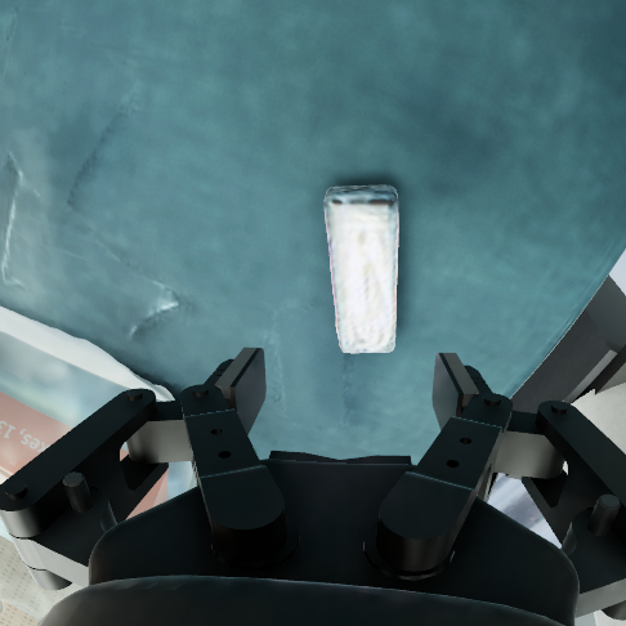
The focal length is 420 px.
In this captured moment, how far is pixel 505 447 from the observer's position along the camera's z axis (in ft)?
0.33

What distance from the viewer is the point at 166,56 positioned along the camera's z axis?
183 millimetres

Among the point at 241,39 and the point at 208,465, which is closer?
the point at 208,465

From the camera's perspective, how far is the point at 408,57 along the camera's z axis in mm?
171

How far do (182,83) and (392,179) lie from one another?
0.12 meters

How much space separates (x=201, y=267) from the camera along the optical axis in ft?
0.85

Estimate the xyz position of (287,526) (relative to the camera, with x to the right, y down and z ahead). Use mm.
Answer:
(-5, 36, 64)

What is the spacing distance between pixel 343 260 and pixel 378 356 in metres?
0.09

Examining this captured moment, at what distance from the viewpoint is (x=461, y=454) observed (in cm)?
7.5

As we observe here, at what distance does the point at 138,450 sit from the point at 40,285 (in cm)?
25.9

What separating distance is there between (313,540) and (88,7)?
10.47 inches

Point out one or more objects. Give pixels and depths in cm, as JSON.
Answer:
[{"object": "white rectangular box", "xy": [366, 259], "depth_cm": 21.8}]

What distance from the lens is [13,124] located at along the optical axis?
21.2 cm

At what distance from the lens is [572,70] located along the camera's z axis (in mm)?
157

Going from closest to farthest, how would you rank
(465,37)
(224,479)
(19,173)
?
(224,479), (465,37), (19,173)

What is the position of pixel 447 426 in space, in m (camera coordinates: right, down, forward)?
(0.029, 0.025, 0.085)

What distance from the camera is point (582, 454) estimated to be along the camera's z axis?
7.6 centimetres

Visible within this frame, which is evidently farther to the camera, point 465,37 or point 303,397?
point 303,397
